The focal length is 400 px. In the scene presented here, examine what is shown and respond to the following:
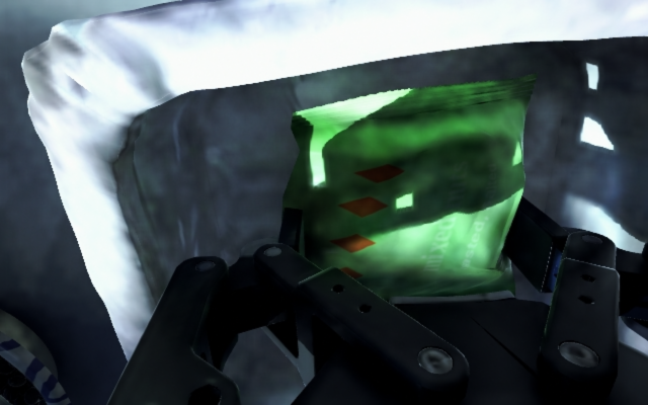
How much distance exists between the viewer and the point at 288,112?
15.6 centimetres

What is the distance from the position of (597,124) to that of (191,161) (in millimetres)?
153

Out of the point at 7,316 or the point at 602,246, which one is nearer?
the point at 602,246

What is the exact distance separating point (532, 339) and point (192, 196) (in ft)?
0.407

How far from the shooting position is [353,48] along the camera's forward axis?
0.275 feet

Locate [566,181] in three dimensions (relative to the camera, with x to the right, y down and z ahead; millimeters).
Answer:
(101, -9, 165)

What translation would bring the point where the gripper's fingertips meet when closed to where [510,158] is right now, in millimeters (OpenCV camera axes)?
(31, -17, -39)

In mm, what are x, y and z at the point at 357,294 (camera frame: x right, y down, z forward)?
(8, 20, 88)

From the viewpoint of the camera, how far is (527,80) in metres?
0.132

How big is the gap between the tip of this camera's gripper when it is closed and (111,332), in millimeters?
176

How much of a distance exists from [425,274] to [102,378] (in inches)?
8.24

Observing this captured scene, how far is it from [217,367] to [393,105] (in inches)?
3.60

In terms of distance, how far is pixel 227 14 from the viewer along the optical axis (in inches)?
3.10

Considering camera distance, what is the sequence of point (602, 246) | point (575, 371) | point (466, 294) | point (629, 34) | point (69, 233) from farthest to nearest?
point (69, 233) → point (466, 294) → point (602, 246) → point (629, 34) → point (575, 371)

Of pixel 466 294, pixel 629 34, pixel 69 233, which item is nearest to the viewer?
pixel 629 34

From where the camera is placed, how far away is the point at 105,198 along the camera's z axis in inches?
3.82

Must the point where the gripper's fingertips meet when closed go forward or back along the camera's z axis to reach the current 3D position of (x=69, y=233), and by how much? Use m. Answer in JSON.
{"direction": "forward", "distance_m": 0.028}

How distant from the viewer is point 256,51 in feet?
0.268

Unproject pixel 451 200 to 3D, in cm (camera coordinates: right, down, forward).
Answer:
(4.2, -0.1, 13.2)

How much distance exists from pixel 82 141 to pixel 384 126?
0.275ft

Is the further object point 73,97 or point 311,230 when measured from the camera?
point 311,230

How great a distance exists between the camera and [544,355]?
7.1 centimetres

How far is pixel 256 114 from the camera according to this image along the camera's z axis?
0.156m

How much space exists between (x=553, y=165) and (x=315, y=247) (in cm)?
10.7

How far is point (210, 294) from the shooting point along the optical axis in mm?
98

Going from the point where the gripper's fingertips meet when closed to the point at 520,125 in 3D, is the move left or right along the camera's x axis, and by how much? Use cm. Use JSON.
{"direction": "right", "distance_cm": 3.5}

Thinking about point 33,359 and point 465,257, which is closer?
point 465,257
